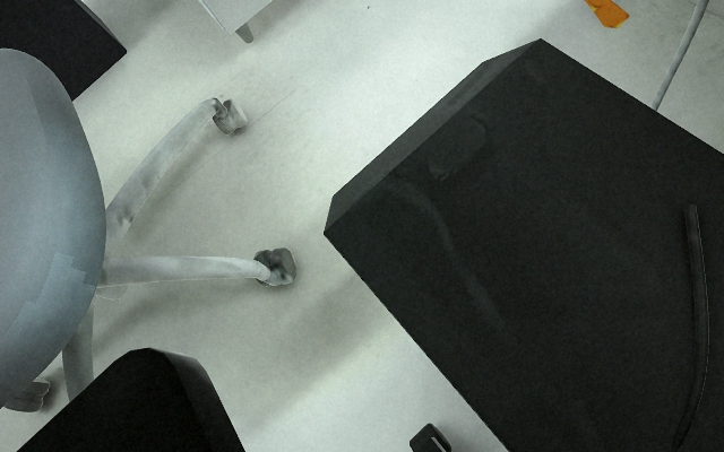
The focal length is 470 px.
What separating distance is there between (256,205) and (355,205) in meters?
0.674

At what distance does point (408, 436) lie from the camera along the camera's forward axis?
2.411 ft

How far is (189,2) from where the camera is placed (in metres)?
1.263

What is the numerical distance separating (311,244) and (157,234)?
36.0cm

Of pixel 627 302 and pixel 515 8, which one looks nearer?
pixel 627 302

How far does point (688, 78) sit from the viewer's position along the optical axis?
2.664ft

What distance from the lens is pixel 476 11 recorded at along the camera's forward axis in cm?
98.7

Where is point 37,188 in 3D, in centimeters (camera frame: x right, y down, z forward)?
(-33.4, -3.9, 48.9)

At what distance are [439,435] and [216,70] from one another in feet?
3.080

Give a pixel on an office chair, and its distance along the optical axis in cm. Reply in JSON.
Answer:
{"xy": [44, 264], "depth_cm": 46.5}

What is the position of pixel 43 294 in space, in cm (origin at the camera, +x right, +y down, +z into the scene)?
(-31.1, 6.7, 46.4)

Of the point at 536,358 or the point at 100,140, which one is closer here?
the point at 536,358

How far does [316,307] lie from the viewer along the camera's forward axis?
2.801 ft

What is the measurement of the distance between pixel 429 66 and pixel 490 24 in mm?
149

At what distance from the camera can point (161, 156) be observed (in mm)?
877

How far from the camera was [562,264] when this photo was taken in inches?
11.02

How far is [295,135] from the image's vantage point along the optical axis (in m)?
1.006

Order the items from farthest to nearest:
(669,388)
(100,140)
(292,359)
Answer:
1. (100,140)
2. (292,359)
3. (669,388)
